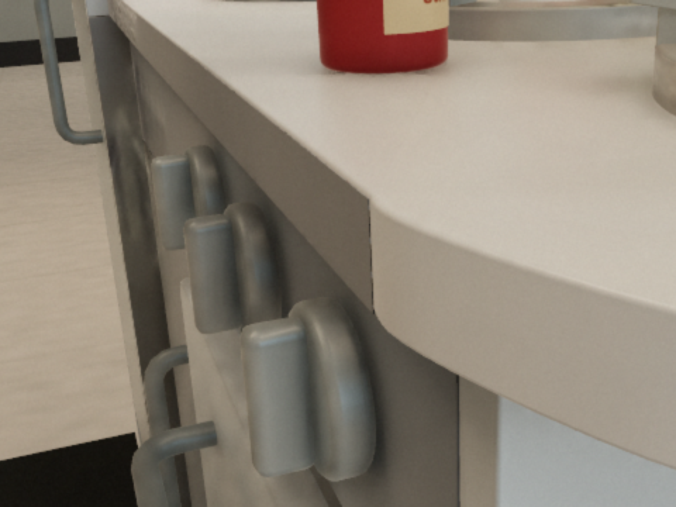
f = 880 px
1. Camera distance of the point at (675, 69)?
About 14.8 cm
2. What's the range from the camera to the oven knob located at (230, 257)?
About 23.7 cm
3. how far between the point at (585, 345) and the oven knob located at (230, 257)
About 15.9 cm
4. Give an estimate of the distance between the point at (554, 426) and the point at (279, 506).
About 11.3 cm
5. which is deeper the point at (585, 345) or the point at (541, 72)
The point at (541, 72)
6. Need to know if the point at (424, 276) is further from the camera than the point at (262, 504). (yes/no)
No
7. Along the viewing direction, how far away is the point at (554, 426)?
About 11.7 cm
